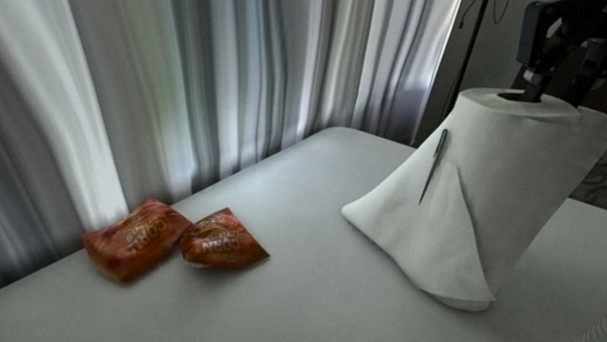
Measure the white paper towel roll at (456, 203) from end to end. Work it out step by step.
True span ≈ 28.1 cm
Edge pixels: (404, 273), (533, 102)
Apparent span = √((533 − 404)² + (273 − 102)²) = 214 px
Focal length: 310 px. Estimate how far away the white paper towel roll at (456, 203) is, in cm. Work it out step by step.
Distance from the camera = focal length × true span ÷ apparent span = 310 × 28.1 ÷ 214 = 40.7 cm
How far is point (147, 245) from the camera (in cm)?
51.8
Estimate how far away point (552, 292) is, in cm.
49.2
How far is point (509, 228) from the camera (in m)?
0.371
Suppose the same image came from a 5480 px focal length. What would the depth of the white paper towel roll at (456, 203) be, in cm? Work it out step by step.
Distance from the camera = focal length × true span ÷ apparent span = 5480 × 28.1 ÷ 214 = 719.6 cm
